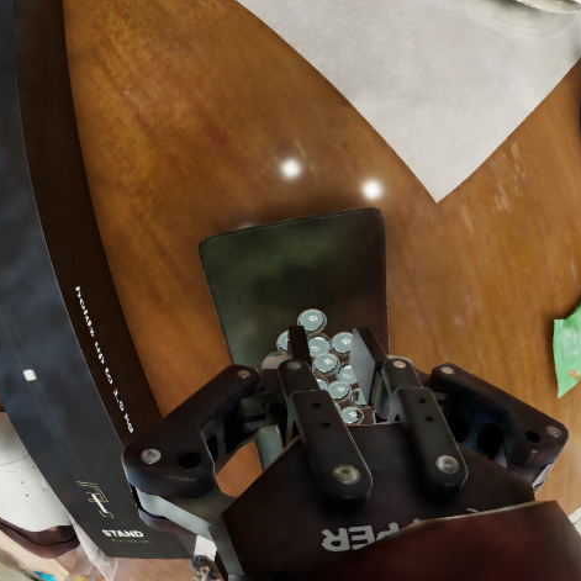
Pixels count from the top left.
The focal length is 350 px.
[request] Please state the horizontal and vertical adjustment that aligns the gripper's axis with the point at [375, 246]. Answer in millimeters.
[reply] right 31, up 43
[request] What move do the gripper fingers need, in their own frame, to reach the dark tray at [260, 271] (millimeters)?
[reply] left 32, up 26, forward 38
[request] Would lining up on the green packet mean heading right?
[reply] Yes
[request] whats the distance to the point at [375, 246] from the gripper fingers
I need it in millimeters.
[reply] 62
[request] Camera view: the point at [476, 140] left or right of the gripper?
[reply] right
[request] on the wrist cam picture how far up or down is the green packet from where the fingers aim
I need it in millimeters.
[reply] down 45
